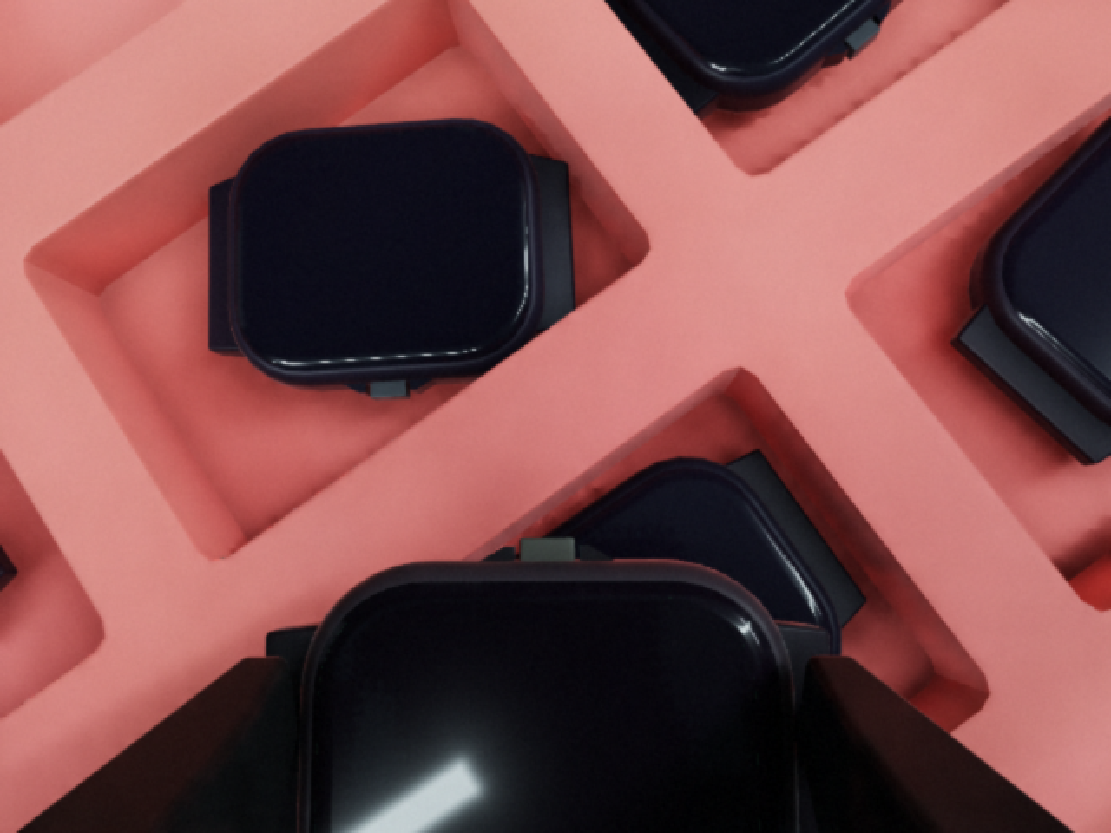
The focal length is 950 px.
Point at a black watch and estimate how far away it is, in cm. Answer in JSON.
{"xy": [386, 209], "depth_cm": 15.4}
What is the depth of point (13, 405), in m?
0.145
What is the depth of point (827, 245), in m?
0.141
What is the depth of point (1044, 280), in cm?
14.6
